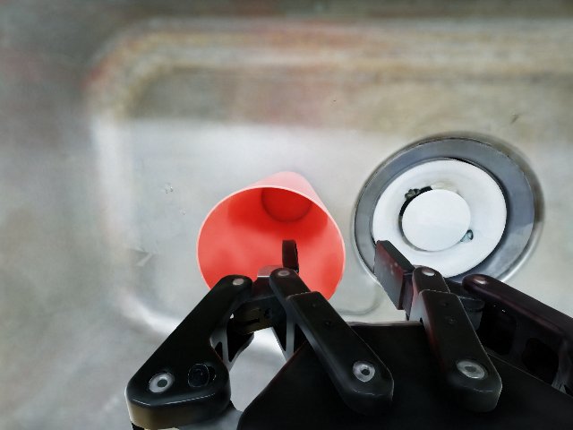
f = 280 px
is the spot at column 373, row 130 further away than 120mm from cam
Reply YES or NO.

YES

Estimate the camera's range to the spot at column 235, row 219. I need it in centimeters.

The depth is 23.2cm.

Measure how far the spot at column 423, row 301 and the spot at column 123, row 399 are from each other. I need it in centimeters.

My estimate is 32.1cm.

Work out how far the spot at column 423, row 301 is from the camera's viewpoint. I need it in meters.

Roughly 0.096m.

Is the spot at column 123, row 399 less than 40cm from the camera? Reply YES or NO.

YES

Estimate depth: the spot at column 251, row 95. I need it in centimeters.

Close to 28.8cm.

